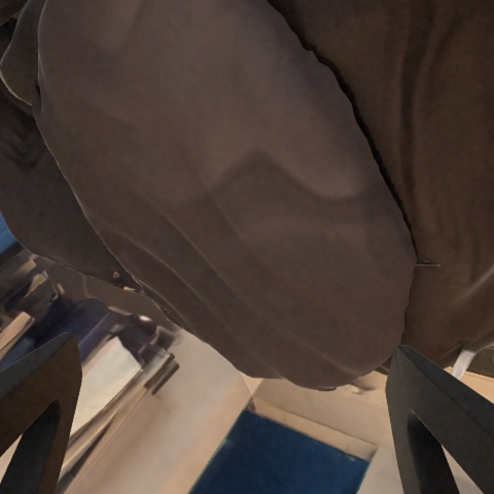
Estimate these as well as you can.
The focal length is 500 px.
Report point (x=208, y=37)'s offset above or below the gripper's aim line in the gripper frame. Answer in a sentence. The tool-frame vertical offset from the gripper line to point (x=208, y=37) comes out to 0.048 meters up.
Is point (x=208, y=37) to the gripper's left or to its right? Answer in a sentence. To bring the tool in line with point (x=208, y=37), nudge it left.
How much farther forward along the tool axis is point (x=208, y=37) than the fingertips? Answer in a sentence. Along the gripper's pointing direction, point (x=208, y=37) lies ahead of the fingertips by 0.173 meters.
